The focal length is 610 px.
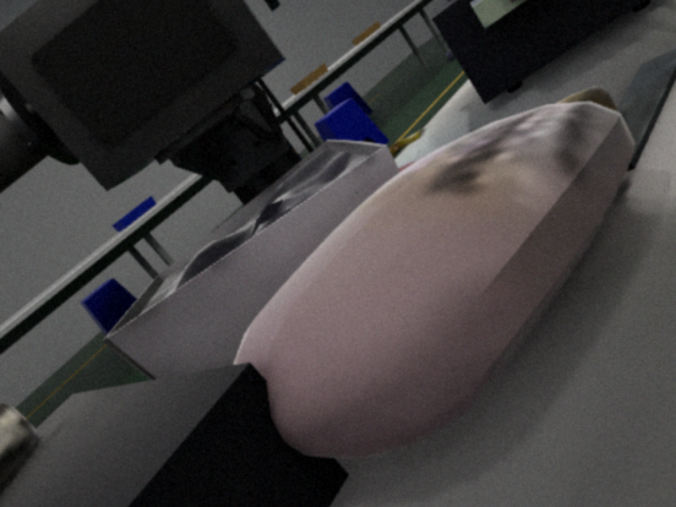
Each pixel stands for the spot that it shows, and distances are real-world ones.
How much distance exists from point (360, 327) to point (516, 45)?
342 mm

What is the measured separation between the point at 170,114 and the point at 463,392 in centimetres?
78.2

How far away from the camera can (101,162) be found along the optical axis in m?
0.867

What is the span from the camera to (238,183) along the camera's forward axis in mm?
1109

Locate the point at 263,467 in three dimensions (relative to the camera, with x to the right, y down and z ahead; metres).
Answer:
(-0.021, 0.061, 0.171)

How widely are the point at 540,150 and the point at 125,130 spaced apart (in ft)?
2.514

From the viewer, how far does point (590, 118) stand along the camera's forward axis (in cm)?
20.6

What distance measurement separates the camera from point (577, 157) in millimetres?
188

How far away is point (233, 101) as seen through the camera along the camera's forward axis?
2.842 ft

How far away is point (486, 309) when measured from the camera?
0.158 m

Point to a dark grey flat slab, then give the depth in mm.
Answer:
(641,120), 261 mm

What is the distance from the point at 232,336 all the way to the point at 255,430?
0.307 feet

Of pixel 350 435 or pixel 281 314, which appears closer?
pixel 350 435

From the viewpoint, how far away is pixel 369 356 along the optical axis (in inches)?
6.06

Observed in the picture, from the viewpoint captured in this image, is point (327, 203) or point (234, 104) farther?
point (234, 104)

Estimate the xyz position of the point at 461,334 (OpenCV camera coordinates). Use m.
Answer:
(0.031, 0.021, 0.154)

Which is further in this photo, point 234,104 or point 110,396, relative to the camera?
point 234,104

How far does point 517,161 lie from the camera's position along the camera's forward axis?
0.622 ft
